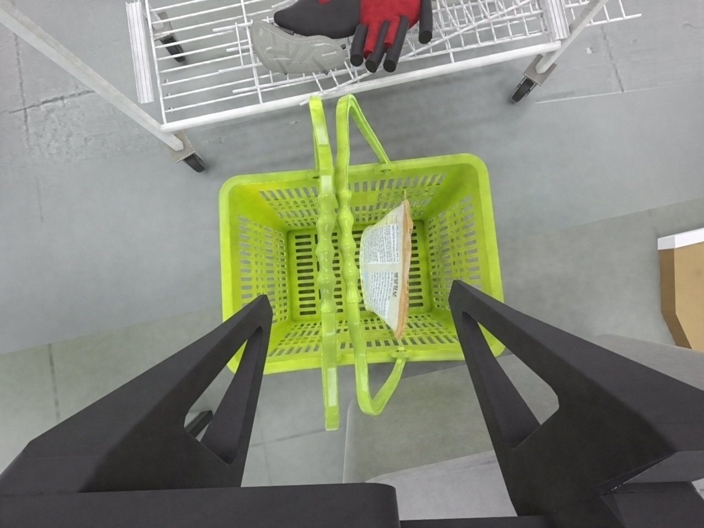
Which is nearer in depth, the snack rack @ (x=39, y=40) or the spot at (x=476, y=115)? -> Closer: the snack rack @ (x=39, y=40)
Say how far the snack rack @ (x=39, y=40) is from the spot at (x=568, y=37). (Unit: metres) -> Just about 0.688 m.
Ranking the snack bag @ (x=391, y=285) and the spot at (x=568, y=37) by distance from the camera, which comes out farther? -> Probably the spot at (x=568, y=37).
Along the viewing direction, how far away is the lime green basket @ (x=469, y=181)? (Unit: metres) -> 0.320 m, roughly.
How much depth separates the spot at (x=493, y=429) from the spot at (x=159, y=249)? (Unit: metres) -> It's 0.403 m deeper.
Please tell me the depth of the spot at (x=204, y=456) as seen from the camera. (Unit: metres) -> Close to 0.068 m.
Which sits further from the lens, the spot at (x=313, y=396) or the spot at (x=224, y=425)? -> The spot at (x=313, y=396) is further away.
Find the real distance, not the image one, between the snack bag @ (x=391, y=285) and the lime green basket @ (x=469, y=181). (Unit: metres) -> I get 0.177 m.
